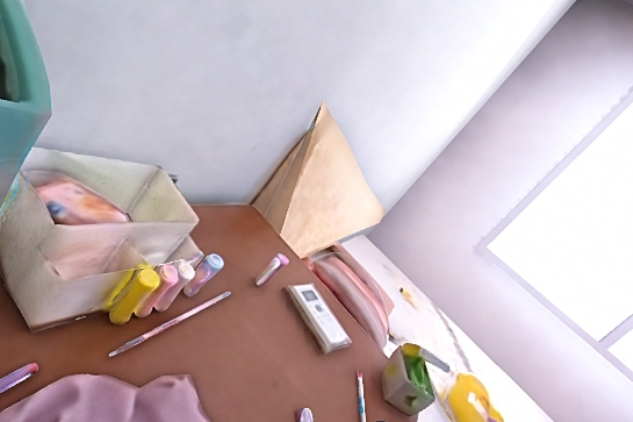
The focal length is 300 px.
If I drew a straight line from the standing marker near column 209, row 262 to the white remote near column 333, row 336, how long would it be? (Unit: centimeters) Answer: About 26.2 centimetres.
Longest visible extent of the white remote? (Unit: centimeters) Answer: About 12.9 centimetres.
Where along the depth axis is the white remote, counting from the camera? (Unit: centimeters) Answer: About 52.2 centimetres.
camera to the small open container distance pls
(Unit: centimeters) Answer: About 50.2 centimetres.
